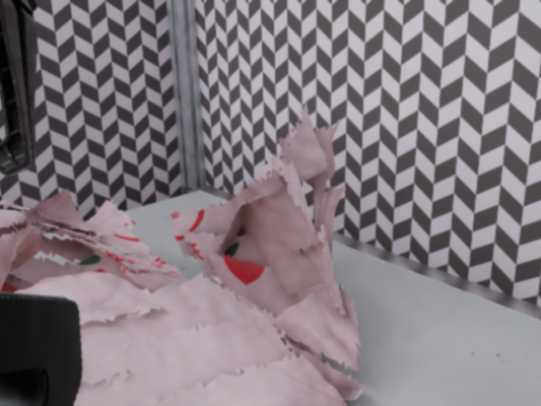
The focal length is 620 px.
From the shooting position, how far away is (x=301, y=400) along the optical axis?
40.1 centimetres

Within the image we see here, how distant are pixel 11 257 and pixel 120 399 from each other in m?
0.121

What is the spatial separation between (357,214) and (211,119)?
30.5cm

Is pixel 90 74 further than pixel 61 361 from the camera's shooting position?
Yes

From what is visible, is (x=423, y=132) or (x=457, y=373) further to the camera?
(x=423, y=132)

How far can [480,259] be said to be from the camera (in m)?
0.641

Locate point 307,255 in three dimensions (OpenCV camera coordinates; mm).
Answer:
(30, 43, 515)

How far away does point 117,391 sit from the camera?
362 mm

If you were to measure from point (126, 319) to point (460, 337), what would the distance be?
299 mm

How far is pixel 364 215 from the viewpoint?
74.9cm

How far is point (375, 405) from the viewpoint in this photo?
45.6cm

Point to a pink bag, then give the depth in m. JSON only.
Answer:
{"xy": [244, 251], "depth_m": 0.586}

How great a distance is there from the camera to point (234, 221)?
1.841 feet

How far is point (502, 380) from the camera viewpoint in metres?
0.479

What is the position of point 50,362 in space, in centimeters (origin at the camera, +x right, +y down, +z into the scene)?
(-2.8, 2.0, 7.8)

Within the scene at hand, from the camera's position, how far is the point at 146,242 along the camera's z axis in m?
0.758

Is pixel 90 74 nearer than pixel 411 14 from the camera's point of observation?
No

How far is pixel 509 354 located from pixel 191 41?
24.66 inches
